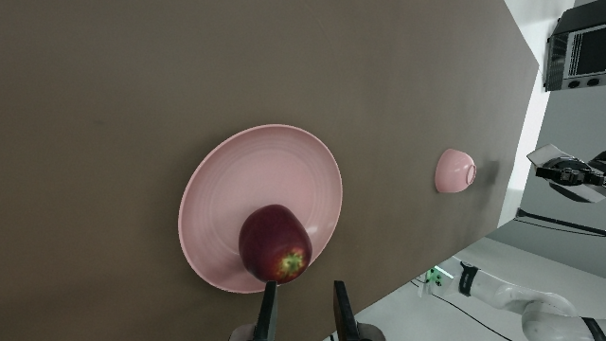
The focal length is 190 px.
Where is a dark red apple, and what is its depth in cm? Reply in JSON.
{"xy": [275, 250], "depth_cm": 16.7}
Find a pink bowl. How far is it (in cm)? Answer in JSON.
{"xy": [450, 170], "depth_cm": 46.8}
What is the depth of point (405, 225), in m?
0.45
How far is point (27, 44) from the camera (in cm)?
13.1
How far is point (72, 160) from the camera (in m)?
0.15
